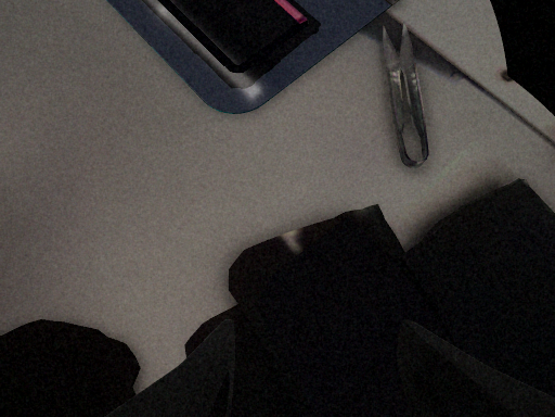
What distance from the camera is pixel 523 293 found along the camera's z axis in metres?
0.22

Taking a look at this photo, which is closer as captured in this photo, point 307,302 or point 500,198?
point 307,302

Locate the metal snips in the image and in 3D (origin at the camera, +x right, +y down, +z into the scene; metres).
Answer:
[411,77], at (0.089, -0.087, 0.264)

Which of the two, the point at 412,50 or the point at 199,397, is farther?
the point at 412,50

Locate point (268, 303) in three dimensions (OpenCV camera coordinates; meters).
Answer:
(-0.005, 0.051, 0.215)

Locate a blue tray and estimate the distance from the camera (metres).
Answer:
[224,91], 0.266 metres

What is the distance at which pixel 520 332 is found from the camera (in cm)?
21.1

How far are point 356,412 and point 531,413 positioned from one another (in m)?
0.14

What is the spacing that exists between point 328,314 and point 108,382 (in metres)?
0.12

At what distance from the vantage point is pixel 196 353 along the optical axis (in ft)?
0.30

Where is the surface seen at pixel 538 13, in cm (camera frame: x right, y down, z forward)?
(1.0, -0.7, 1.5)

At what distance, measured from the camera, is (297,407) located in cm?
19.4

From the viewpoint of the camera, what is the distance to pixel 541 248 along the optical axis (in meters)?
0.23

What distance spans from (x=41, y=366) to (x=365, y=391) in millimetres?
171

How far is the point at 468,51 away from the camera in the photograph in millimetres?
279

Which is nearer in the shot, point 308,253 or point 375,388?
point 375,388

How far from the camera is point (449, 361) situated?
0.286 ft

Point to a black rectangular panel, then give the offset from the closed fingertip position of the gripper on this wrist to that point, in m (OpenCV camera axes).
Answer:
(292, 32), offset (-0.002, -0.164, 0.160)

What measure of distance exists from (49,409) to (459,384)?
208 millimetres

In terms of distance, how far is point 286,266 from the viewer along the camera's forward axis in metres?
0.22
